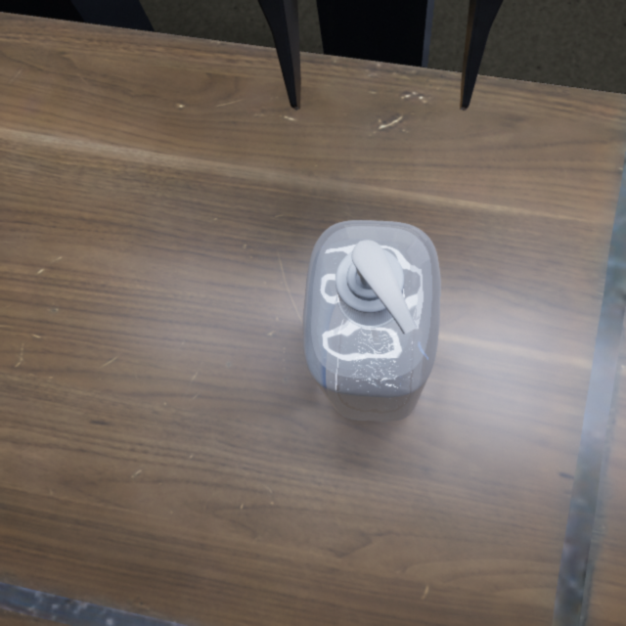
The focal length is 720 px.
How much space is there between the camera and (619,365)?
20.54 inches

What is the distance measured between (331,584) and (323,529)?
0.037 m

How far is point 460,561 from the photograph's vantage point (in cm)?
50.3

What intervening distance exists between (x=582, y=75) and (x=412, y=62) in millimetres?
674

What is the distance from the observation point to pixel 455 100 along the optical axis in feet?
1.901

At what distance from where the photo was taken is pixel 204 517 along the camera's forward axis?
0.526 m

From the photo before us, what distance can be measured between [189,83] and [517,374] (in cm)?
35.7

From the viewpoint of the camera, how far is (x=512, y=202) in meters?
0.556

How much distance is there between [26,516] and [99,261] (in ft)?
0.664

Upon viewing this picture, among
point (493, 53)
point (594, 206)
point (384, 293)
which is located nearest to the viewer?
point (384, 293)

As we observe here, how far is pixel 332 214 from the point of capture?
1.864 feet

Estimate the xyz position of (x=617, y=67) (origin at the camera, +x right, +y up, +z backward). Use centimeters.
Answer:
(63.6, 51.4, -150.3)

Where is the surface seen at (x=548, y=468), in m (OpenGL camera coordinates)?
(0.167, -0.110, -0.511)

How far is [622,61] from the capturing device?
1505 millimetres

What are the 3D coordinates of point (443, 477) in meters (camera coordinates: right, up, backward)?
(0.094, -0.118, -0.516)

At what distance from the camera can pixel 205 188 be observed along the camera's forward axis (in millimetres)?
583

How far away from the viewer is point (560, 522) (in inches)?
19.76

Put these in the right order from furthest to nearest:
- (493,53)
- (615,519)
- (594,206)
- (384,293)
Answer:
(493,53)
(594,206)
(615,519)
(384,293)

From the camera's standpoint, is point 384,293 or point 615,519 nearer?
point 384,293

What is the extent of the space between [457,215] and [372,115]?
10.9cm

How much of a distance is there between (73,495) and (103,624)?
94 mm

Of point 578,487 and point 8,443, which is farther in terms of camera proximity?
point 8,443

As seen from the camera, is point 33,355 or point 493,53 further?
point 493,53
